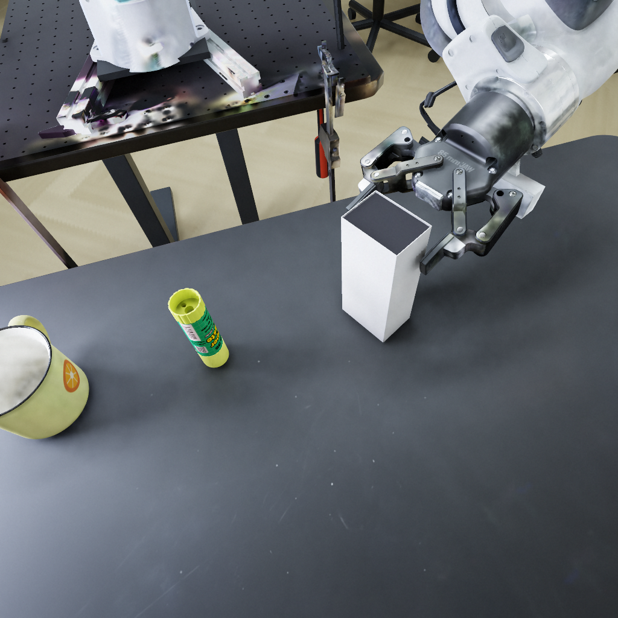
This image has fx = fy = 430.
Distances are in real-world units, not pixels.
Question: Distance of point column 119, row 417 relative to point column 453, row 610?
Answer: ~361 mm.

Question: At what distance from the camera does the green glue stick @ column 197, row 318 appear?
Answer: ~397 mm.

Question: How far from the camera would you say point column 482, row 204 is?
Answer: ~581 mm.

